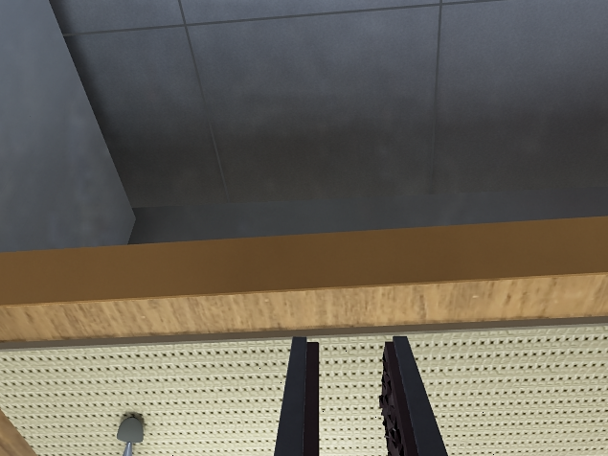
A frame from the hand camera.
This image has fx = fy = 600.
[request] Along the viewing direction, how far away is the surface at (294, 37)?
[reply] 95.6 cm
[request] Please report the distance between the lens and the surface at (430, 415).
[reply] 11.7 cm
[request] Estimate how far the surface at (430, 415) lies from the surface at (232, 388) in the physical scene.
[reply] 17.4 cm
[request] At what distance from the camera does the surface at (557, 87) appear?
[reply] 100.6 cm
